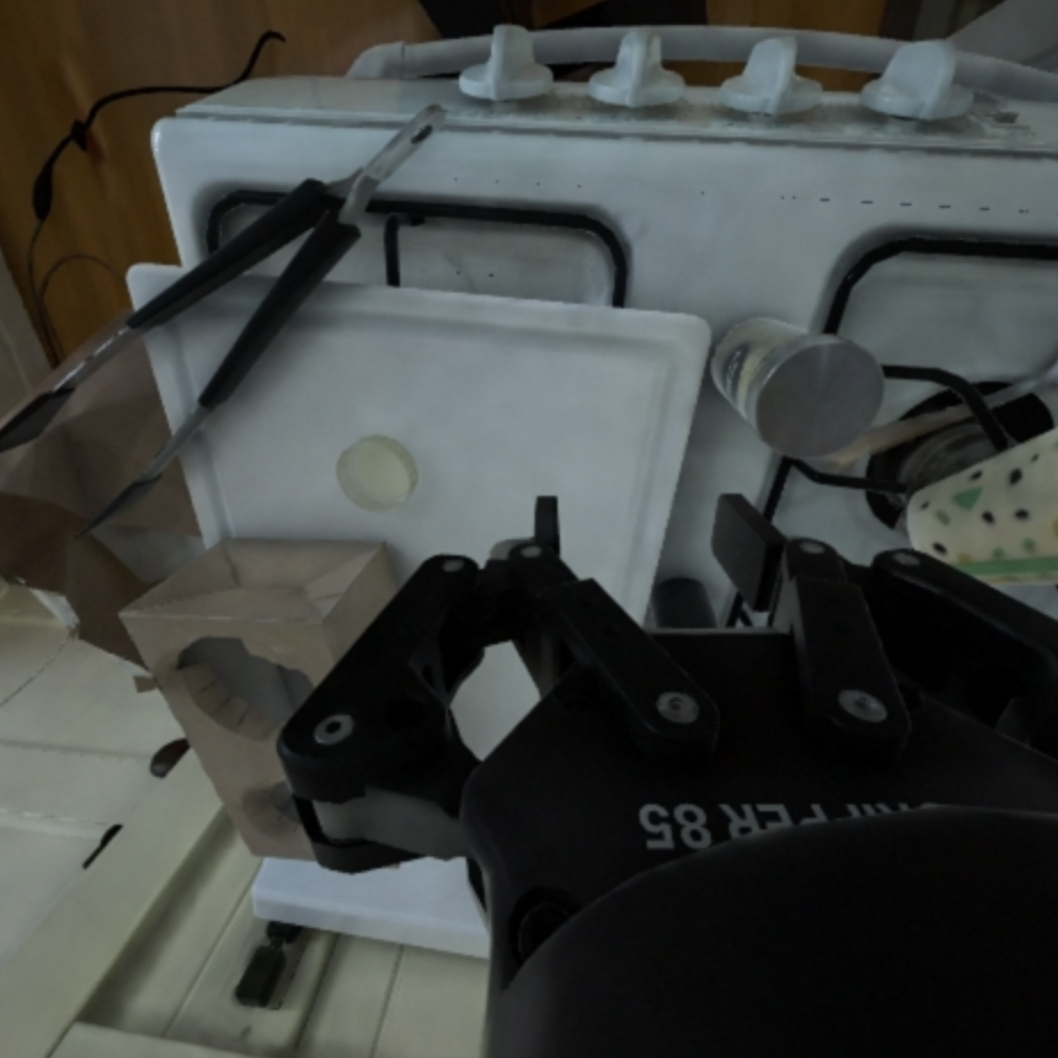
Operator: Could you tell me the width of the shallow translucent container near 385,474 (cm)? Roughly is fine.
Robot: About 4 cm
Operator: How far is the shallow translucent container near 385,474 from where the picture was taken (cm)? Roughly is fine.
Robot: About 27 cm
